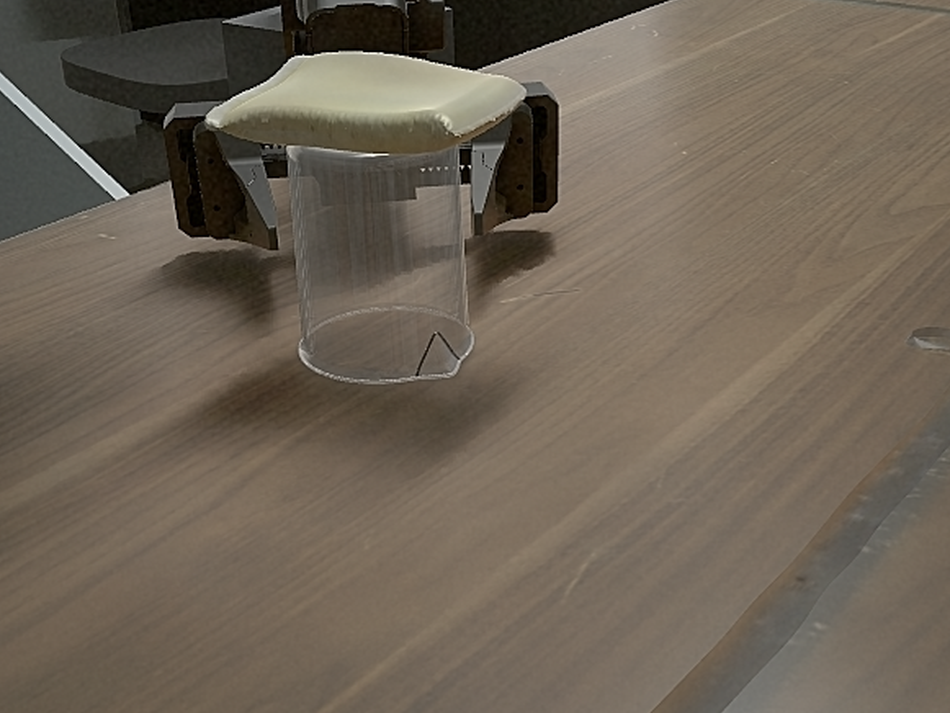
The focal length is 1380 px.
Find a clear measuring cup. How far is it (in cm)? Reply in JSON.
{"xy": [412, 277], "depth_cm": 54.3}
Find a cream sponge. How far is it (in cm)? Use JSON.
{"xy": [322, 84], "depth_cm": 54.7}
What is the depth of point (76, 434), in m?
0.527
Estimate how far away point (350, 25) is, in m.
0.643
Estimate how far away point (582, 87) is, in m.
0.951
